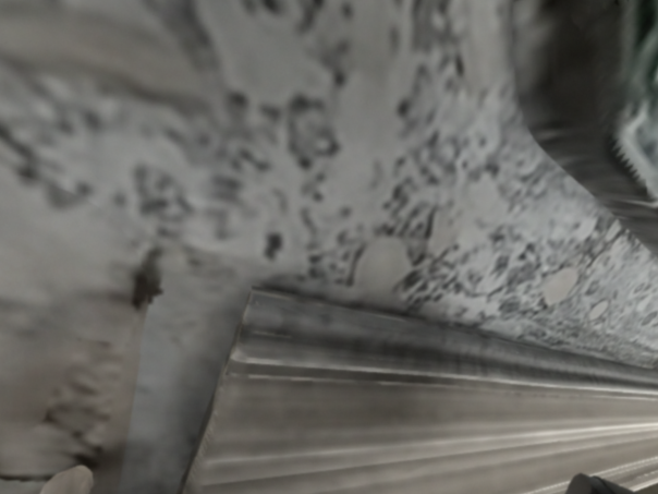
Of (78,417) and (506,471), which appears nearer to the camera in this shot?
(78,417)

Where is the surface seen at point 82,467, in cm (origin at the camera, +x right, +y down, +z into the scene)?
(-6.3, 6.0, 6.9)

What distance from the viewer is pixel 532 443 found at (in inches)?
4.24

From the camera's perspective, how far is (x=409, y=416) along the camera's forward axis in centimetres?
7.5

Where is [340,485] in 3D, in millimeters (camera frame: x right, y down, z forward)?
(6, 82, 75)

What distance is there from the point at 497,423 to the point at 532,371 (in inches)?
1.06

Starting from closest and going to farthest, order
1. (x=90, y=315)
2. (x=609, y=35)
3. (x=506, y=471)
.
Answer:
1. (x=609, y=35)
2. (x=90, y=315)
3. (x=506, y=471)

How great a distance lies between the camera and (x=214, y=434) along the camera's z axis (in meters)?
0.057

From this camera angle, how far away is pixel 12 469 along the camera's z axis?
7.2cm

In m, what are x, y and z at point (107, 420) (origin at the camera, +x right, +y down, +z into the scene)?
(-0.058, 0.049, 0.072)

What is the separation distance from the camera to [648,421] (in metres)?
0.148

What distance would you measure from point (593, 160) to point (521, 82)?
0.028 metres

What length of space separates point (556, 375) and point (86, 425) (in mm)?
173

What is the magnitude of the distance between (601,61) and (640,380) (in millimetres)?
229

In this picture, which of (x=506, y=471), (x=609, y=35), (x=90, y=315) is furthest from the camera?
(x=506, y=471)

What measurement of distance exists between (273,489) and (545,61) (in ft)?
0.423

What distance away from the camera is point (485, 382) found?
0.086 meters

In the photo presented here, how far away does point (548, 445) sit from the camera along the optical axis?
115 mm

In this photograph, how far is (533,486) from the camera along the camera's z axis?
10.6 cm

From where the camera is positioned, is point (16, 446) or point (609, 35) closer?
point (609, 35)

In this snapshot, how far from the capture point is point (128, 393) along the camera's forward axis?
0.231 feet

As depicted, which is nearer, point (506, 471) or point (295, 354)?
point (295, 354)

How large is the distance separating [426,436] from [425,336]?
0.133 ft
